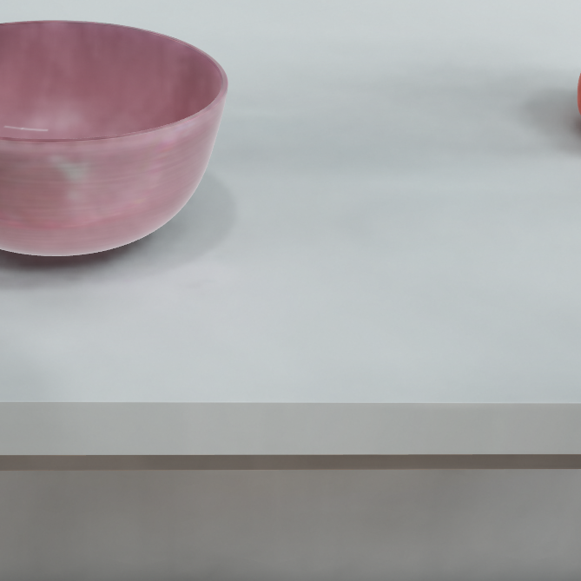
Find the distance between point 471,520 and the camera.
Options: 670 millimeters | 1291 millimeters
1291 millimeters
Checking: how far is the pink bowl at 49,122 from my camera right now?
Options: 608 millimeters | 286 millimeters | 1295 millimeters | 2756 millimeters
608 millimeters
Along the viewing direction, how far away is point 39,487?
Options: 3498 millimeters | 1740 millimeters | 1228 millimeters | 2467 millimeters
1228 millimeters
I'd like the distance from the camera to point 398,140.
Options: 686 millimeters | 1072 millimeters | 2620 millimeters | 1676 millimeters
686 millimeters
